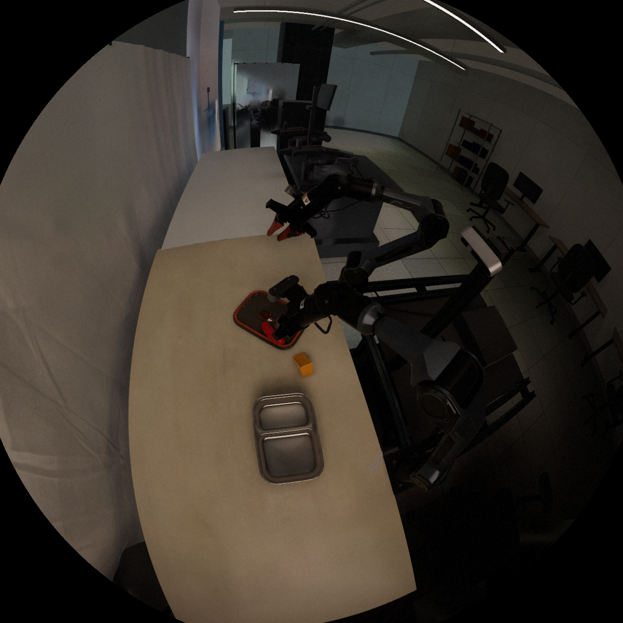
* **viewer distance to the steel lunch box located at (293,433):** 53.4 cm.
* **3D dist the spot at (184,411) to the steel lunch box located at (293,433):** 30.6 cm.
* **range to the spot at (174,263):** 82.2 cm.
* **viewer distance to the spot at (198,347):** 64.2 cm.
